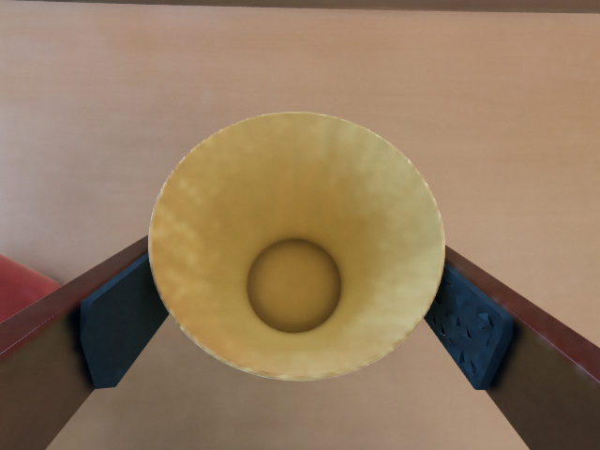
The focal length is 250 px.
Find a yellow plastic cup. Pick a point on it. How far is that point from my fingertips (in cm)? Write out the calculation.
Where the fingertips would meet: pixel (296, 244), depth ~ 9.6 cm
Yellow plastic cup: pixel (276, 219), depth ~ 12.9 cm
Forward = object depth - fingertip depth = 12.9 - 9.6 = 3.3 cm
Right of the fingertips ~ -1.1 cm
Down from the fingertips ~ -1.0 cm
Distance = sqrt(forward**2 + right**2 + down**2) = sqrt(3.3**2 + (-1.1)**2 + (-1.0)**2) = 3.6 cm
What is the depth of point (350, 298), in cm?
11.6
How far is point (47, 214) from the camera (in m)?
0.199
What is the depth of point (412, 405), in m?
0.149
